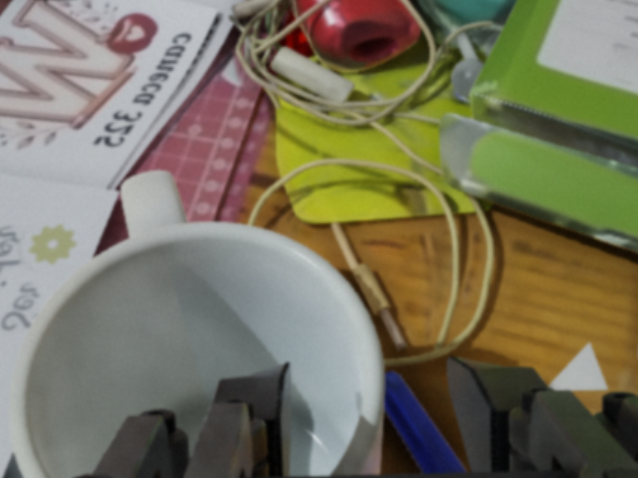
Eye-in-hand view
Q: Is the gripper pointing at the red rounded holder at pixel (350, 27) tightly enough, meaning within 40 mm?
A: no
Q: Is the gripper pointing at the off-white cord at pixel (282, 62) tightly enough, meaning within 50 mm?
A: no
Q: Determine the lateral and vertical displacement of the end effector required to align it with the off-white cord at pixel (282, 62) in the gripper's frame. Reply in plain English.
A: In the end effector's frame, pointing the fingers straight at the off-white cord at pixel (282, 62) calls for a shift of 2.5 cm to the left and 7.5 cm up.
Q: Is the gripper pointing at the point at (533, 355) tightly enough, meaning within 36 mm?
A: no
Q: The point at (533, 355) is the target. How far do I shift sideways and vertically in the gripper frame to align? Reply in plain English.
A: The in-plane displacement from the gripper axis to the point at (533, 355) amounts to 5.9 cm to the right and 2.1 cm down.
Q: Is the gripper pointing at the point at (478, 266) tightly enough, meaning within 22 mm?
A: no
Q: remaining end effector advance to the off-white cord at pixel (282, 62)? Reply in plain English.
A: Projected onto the approach axis, the distance from the fingertips to the off-white cord at pixel (282, 62) comes to 16.0 cm.
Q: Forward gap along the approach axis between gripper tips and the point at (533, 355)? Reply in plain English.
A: In the gripper's forward direction, the gap from the tips to the point at (533, 355) measures 9.3 cm.
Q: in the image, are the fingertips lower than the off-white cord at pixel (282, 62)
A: Yes.
